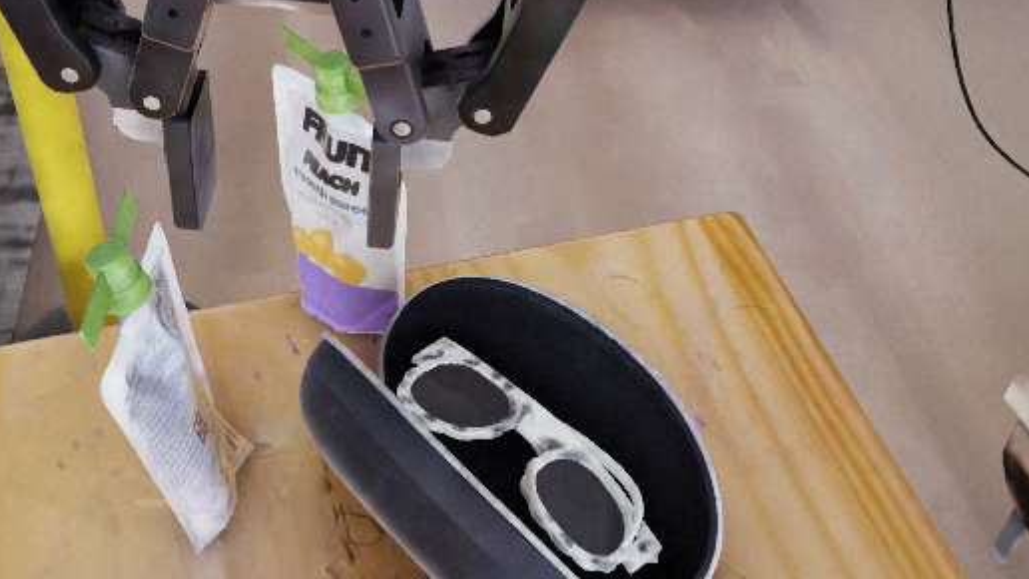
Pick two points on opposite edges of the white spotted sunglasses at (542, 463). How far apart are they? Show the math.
Real size ≈ 12.1 cm
Endpoints: (419, 351), (650, 562)
Apparent size = √((650 - 419)² + (562 - 351)²) = 313 px
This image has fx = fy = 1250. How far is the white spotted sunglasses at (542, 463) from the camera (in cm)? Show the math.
Distance from the camera = focal length · real size / apparent size = 1250 · 12.1 / 313 = 48.3 cm
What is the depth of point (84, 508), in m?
0.482
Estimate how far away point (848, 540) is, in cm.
47.7
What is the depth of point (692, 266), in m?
0.580
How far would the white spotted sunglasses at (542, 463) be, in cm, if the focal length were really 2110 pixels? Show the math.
Distance from the camera = focal length · real size / apparent size = 2110 · 12.1 / 313 = 81.6 cm
